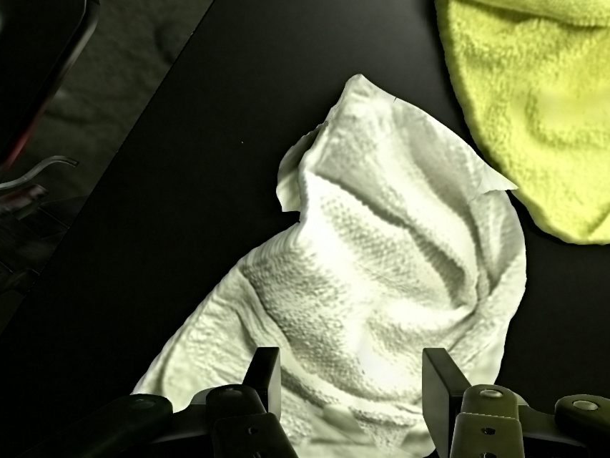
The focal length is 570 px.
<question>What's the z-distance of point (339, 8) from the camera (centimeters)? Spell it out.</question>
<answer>thirty-five centimetres</answer>
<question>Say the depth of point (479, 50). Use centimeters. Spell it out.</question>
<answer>thirty-three centimetres</answer>
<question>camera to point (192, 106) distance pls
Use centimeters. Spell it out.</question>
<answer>thirty-six centimetres</answer>
